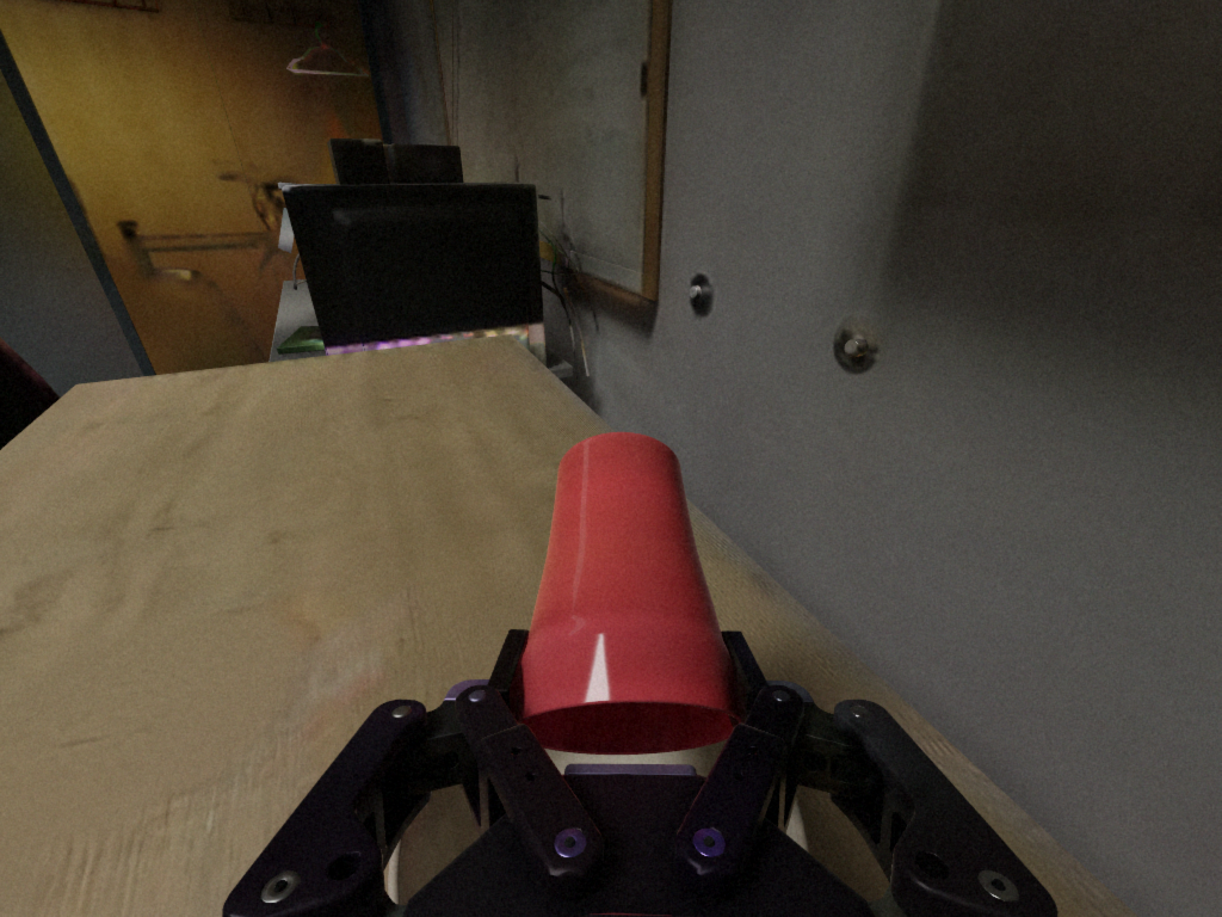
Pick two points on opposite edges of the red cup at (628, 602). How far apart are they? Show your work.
True size ≈ 12.3 cm
Endpoints: (628, 432), (628, 754)
Apparent size = 754 − 432 = 322 px
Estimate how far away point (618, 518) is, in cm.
18.3
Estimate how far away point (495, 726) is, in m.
0.130
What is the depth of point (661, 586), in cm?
16.5
